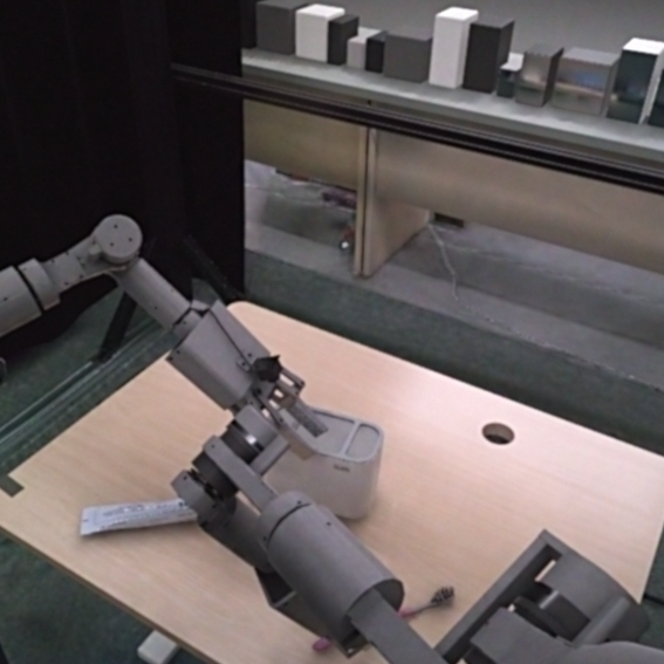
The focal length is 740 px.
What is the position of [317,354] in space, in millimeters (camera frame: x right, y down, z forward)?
(-24, 38, 1276)

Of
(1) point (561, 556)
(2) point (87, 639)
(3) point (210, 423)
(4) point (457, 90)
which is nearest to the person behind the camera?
(1) point (561, 556)

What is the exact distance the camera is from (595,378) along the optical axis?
7.171 feet

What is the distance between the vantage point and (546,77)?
2.060 meters

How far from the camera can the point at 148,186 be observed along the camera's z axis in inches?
85.49

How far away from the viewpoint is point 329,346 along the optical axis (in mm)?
1296

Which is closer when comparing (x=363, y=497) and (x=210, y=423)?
(x=363, y=497)

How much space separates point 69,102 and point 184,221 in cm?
45.6

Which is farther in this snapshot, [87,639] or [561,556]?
[87,639]

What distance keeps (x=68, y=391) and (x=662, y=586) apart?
5.085 ft

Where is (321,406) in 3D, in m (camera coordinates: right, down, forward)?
(-0.017, 0.118, 1.166)

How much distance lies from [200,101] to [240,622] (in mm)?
1624

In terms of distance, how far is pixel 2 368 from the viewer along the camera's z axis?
206.8 cm

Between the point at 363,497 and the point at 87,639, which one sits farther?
the point at 87,639

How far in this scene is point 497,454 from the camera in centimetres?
108.9

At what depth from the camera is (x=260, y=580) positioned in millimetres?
686

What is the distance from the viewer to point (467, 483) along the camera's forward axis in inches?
41.04

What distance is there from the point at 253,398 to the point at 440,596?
12.65 inches

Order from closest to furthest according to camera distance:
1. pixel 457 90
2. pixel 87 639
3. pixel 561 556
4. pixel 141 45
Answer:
pixel 561 556 → pixel 87 639 → pixel 141 45 → pixel 457 90

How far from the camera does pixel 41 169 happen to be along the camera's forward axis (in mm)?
2069

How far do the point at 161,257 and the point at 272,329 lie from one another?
1.078 meters

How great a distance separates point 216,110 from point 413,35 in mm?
633

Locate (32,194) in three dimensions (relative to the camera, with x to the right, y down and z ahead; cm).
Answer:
(-82.3, -37.6, 204.3)
